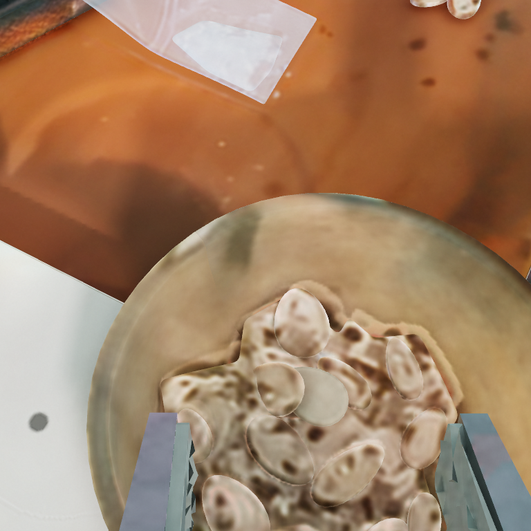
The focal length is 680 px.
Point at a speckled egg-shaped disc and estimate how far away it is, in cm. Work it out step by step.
Pixel: (302, 317)
Opposite edges: (301, 288), (301, 357)
Size in pixels = 357 − 288 = 69 px
True size ≈ 1.8 cm
Distance = focal length × true size / size in pixels = 680 × 1.8 / 69 = 17.7 cm
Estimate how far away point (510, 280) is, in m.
0.150
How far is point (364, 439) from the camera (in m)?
0.156
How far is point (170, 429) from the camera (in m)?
0.104
